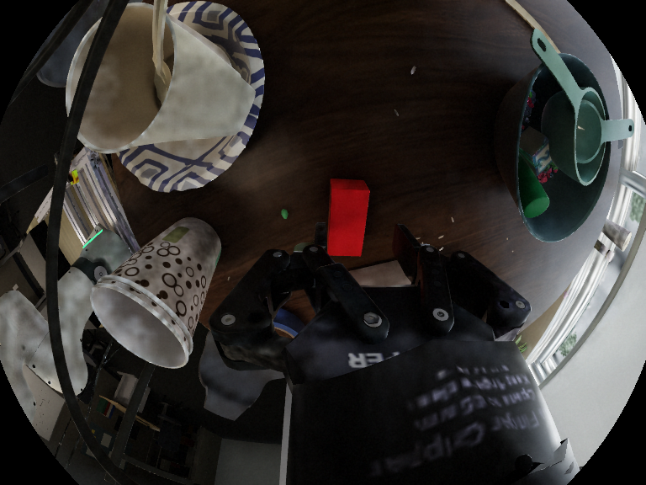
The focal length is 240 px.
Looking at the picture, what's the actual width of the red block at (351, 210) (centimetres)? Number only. 3.0
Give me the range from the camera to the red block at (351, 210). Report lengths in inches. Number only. 7.1
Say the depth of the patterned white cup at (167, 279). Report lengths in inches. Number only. 5.2
